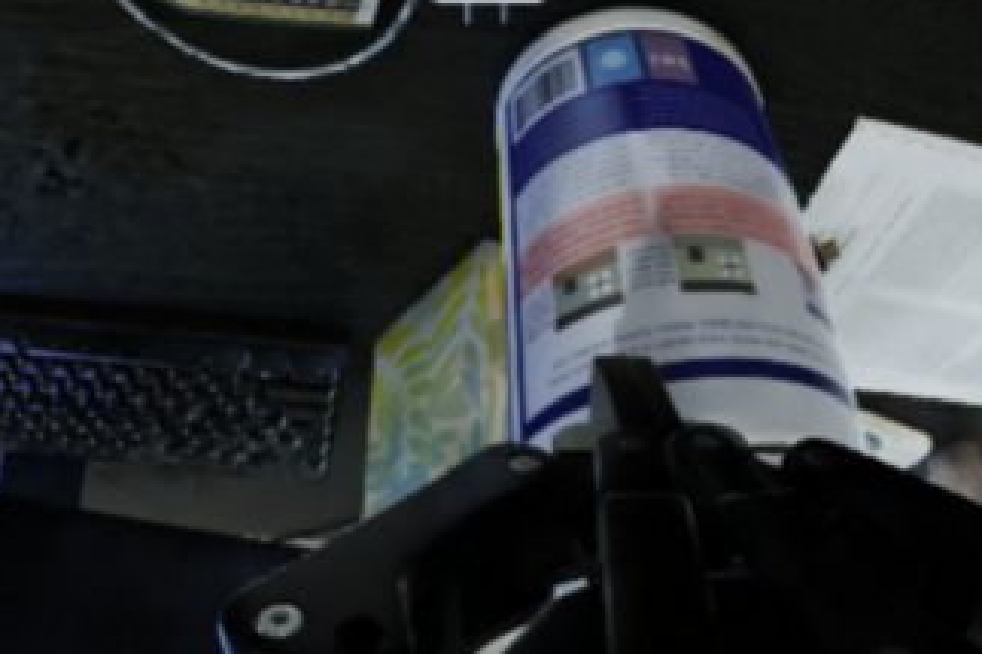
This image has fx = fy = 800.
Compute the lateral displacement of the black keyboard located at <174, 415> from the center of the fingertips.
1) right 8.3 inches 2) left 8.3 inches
2

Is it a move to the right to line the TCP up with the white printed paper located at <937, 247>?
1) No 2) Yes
2

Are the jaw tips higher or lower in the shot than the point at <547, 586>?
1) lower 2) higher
2

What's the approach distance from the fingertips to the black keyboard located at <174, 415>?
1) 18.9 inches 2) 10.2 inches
2

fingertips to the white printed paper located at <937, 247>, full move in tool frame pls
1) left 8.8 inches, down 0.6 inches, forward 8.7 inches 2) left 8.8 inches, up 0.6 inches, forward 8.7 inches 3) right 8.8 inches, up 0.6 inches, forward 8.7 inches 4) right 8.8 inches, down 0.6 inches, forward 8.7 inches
4

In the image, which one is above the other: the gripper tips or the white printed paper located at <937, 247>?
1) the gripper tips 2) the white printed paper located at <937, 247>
2

